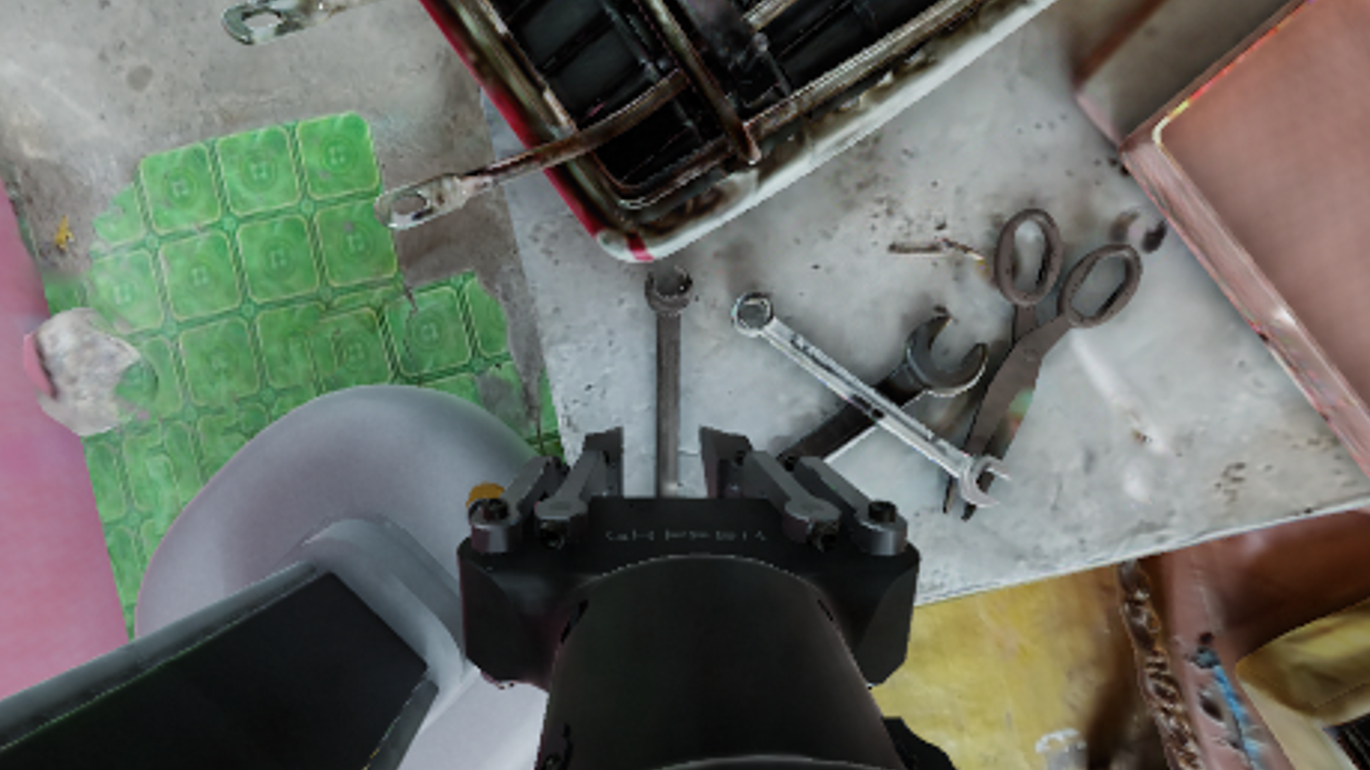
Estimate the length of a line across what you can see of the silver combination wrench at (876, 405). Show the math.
True size ≈ 13.0 cm
Endpoints: (731, 304), (978, 477)
Size in the image = √((978 - 731)² + (477 - 304)²) = 302 px
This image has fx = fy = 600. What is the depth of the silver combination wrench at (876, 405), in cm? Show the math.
Depth = focal length · true size / size in the image = 600 · 13.0 / 302 = 25.8 cm
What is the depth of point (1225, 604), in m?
0.590
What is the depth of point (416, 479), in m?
0.716
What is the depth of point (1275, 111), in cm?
25.8
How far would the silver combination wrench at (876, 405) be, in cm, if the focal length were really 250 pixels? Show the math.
Depth = focal length · true size / size in the image = 250 · 13.0 / 302 = 10.8 cm
